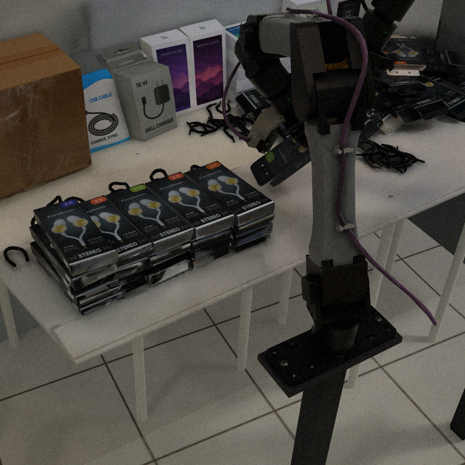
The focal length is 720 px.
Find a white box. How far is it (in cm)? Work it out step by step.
Position in the image: (211, 82)
Edges: (200, 22), (215, 103)
Size in the image = sqrt((215 - 200)**2 + (103 - 22)**2) = 82 px
True size ~ 17.9 cm
Distance from the camera = focal length * true size / size in the image = 720 * 17.9 / 82 = 157.2 cm
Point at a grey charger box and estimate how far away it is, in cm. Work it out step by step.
Position in the image: (151, 113)
Edges: (128, 44), (160, 134)
Size in the image = sqrt((160 - 128)**2 + (134 - 44)**2) = 96 px
True size ~ 19.9 cm
Distance from the camera = focal length * true size / size in the image = 720 * 19.9 / 96 = 149.2 cm
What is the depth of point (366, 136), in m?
1.497
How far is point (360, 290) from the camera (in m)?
1.000
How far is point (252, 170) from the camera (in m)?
1.338
